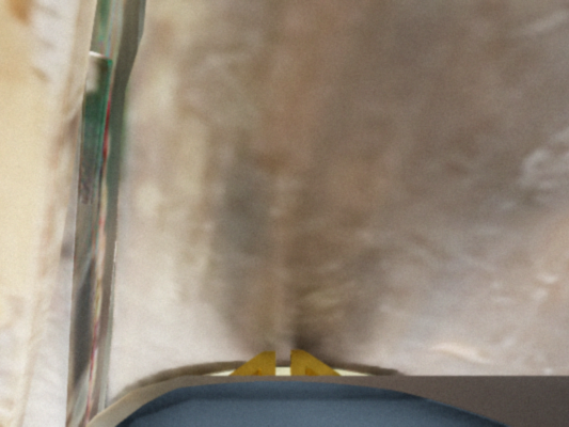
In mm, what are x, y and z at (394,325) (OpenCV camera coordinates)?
(31, 32, 111)

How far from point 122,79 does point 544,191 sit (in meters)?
0.111

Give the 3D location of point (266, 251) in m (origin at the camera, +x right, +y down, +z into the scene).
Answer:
(-0.005, 0.010, 0.101)

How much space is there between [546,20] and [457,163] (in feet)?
0.101

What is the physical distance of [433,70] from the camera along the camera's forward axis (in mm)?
79

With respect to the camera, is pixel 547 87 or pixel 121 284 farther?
pixel 121 284

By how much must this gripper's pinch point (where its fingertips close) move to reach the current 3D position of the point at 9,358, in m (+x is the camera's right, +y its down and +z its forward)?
(-0.082, 0.001, 0.000)

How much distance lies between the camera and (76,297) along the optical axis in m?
0.116

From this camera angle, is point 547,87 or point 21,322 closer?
point 547,87

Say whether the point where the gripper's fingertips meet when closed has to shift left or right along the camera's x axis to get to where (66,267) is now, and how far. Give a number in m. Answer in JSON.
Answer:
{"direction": "left", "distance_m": 0.060}

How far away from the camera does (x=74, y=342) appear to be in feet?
0.409

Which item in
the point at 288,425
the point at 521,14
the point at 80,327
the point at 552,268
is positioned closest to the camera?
the point at 288,425

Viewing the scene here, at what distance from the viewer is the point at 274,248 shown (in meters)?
0.100

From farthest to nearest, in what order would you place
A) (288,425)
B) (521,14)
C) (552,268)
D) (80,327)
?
(80,327)
(552,268)
(521,14)
(288,425)

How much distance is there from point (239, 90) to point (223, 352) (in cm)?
7.9

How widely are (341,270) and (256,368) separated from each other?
3.4 cm

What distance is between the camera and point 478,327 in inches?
4.34

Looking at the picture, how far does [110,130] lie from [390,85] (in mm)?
76

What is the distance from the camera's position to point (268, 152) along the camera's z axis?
8.8 cm

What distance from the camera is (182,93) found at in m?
0.083

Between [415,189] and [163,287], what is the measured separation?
0.072 meters

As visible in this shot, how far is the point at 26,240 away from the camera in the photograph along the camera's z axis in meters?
0.095

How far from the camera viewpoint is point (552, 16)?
74 mm

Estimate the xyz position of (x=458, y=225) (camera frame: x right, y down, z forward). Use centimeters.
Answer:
(4.2, 0.3, 9.5)

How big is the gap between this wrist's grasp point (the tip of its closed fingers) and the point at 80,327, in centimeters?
6.9

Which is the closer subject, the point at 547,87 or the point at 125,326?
the point at 547,87
